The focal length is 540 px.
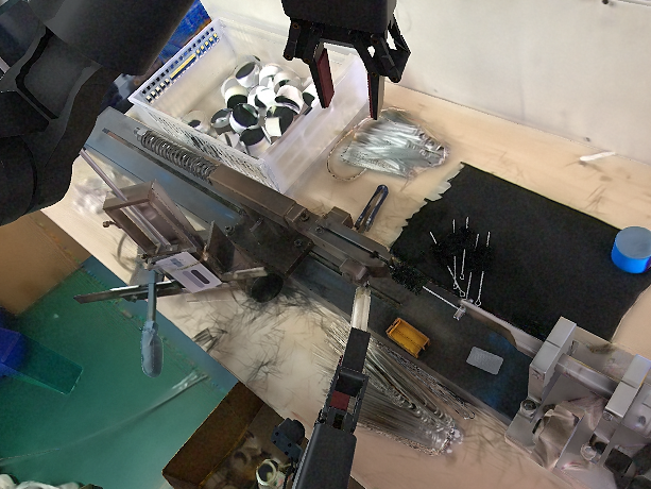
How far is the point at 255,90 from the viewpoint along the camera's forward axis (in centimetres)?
105.5

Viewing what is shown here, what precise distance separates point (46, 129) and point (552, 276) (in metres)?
0.64

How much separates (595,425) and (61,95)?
56.3 centimetres

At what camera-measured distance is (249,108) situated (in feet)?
3.45

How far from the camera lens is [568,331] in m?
0.51

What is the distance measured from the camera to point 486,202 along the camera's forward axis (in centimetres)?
83.0

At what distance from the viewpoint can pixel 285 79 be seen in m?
1.05

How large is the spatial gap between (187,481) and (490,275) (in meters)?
0.90

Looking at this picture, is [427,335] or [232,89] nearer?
[427,335]

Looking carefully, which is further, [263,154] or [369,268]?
[263,154]

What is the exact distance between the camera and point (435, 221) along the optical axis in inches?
32.95

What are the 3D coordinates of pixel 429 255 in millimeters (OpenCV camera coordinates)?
(156, 17, 807)

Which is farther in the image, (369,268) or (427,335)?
(427,335)

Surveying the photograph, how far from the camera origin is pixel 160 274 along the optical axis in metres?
0.83

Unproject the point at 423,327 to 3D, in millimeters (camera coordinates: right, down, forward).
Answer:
(128, 109, 705)

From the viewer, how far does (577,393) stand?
575mm

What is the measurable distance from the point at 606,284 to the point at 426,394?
0.914 ft
